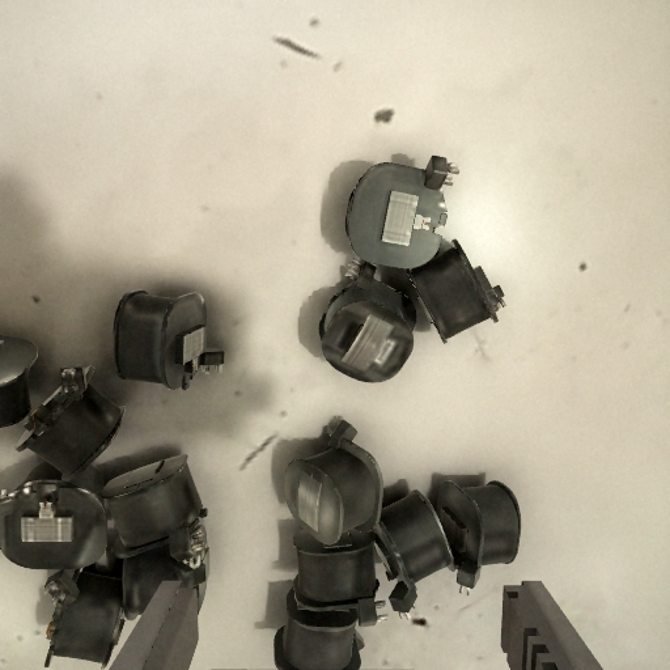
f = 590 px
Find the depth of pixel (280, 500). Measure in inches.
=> It's 9.3 in away.
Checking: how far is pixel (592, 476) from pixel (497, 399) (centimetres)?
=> Best guess: 5.7 cm.
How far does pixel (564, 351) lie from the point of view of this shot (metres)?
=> Close to 0.238 m.
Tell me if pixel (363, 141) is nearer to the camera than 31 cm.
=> Yep.
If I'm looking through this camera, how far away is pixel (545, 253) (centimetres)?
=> 22.9 cm.
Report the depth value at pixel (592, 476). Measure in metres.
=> Roughly 0.252 m.
